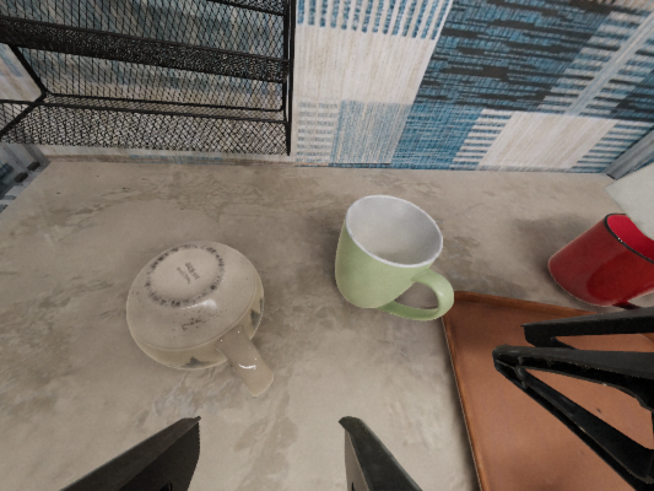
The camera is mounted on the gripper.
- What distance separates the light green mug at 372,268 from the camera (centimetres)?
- Somewhere near 18.9 cm.
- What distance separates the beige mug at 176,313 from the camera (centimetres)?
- Somewhere near 14.6 cm.
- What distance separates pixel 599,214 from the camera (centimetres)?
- Somewhere near 46.9 cm.
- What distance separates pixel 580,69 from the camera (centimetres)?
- Somewhere near 42.6 cm.
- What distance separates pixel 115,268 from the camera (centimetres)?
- Somewhere near 24.9 cm.
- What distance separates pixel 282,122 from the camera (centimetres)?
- Somewhere near 26.2 cm.
